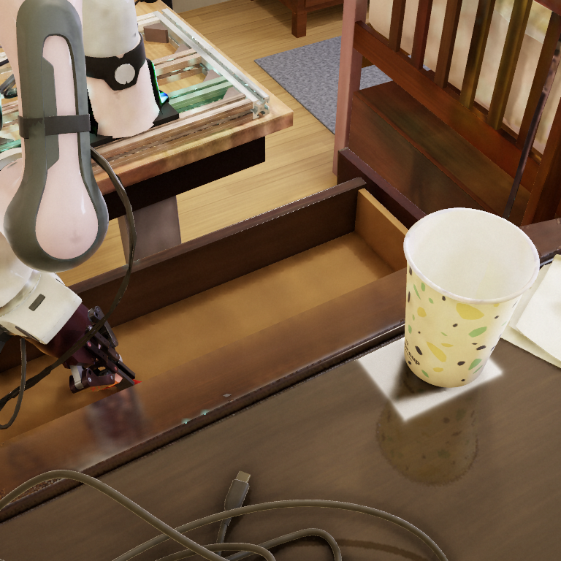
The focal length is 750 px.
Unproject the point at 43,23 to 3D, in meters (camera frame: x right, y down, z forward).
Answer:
(-0.214, -0.232, 0.677)

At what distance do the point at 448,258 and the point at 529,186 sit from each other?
1.19 metres

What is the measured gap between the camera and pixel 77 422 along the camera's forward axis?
2.380 feet

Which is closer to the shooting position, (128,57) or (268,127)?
(128,57)

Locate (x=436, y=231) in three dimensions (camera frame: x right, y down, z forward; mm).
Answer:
(110, -34, 529)

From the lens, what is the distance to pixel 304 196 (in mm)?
2393

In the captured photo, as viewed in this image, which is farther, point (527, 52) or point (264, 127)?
point (527, 52)

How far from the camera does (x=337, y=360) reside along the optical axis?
0.57 meters

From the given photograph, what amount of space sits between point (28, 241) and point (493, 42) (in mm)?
1270

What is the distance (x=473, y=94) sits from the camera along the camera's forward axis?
5.668 ft

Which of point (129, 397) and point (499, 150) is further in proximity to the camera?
point (499, 150)

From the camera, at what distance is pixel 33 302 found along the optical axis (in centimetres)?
81.0

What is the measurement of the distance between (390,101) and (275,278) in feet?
3.90

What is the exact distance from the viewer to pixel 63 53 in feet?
2.27

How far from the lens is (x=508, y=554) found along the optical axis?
0.46 metres

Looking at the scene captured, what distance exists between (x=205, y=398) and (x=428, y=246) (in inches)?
8.31

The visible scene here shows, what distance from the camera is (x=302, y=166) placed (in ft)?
8.22
